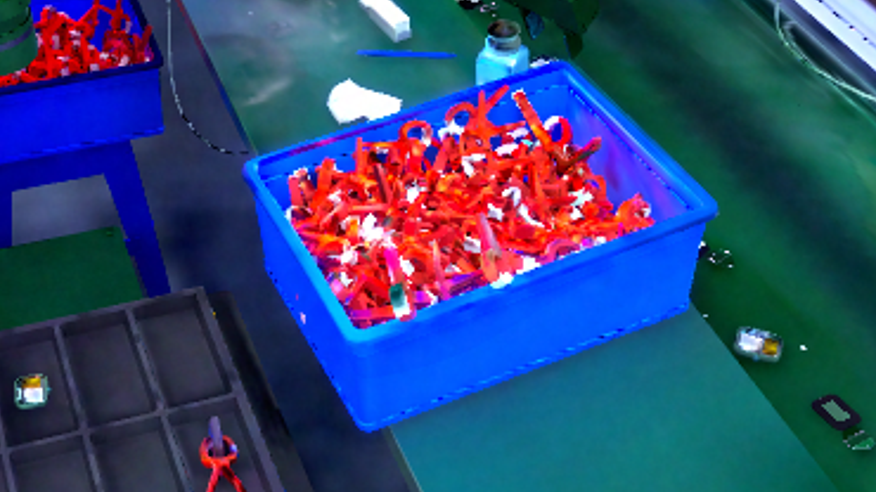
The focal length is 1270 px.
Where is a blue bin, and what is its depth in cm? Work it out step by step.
Pixel: (657, 275)
Endpoints: (286, 305), (671, 158)
Apparent size = sqrt((671 - 286)^2 + (305 - 158)^2) = 412 px
Actual size: about 44.3 cm
Distance = focal length * actual size / apparent size = 1270 * 44.3 / 412 = 136.6 cm
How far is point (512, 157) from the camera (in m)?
1.48
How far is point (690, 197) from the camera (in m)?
1.32
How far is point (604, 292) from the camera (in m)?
1.32
